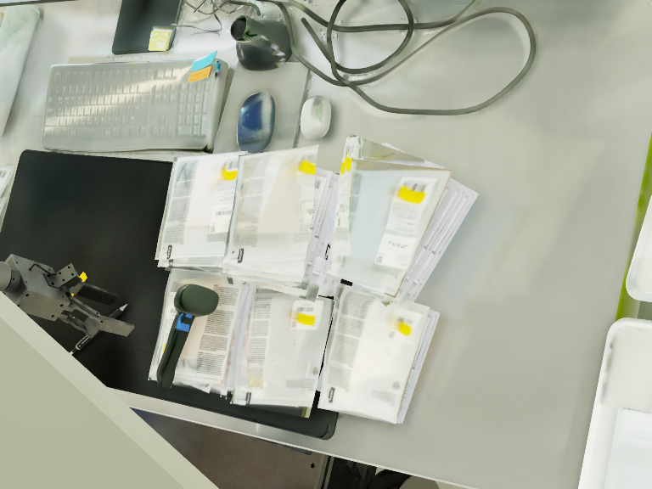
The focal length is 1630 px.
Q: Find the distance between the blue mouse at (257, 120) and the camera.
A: 261 centimeters
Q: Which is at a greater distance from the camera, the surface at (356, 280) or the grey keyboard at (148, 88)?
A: the grey keyboard at (148, 88)
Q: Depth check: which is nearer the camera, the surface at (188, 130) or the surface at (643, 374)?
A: the surface at (643, 374)
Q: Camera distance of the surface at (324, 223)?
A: 240 centimeters
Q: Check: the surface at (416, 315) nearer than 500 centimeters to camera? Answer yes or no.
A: yes
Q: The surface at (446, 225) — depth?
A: 230 centimeters
